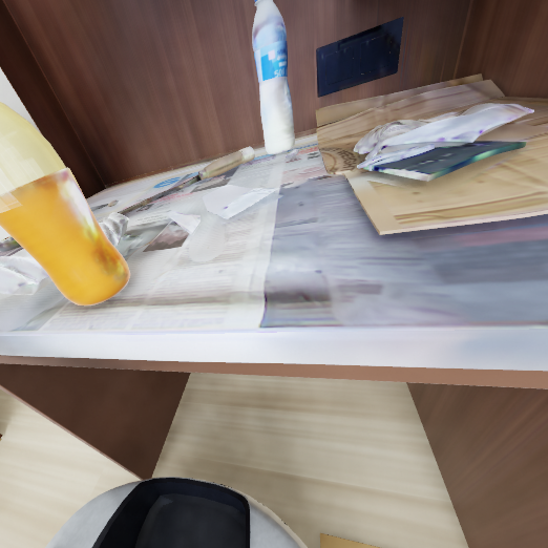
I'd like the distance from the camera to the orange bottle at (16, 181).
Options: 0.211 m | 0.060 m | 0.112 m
0.112 m

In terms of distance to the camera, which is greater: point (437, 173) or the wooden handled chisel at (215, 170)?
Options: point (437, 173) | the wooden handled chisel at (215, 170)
the wooden handled chisel at (215, 170)

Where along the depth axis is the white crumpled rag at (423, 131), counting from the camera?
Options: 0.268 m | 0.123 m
0.268 m

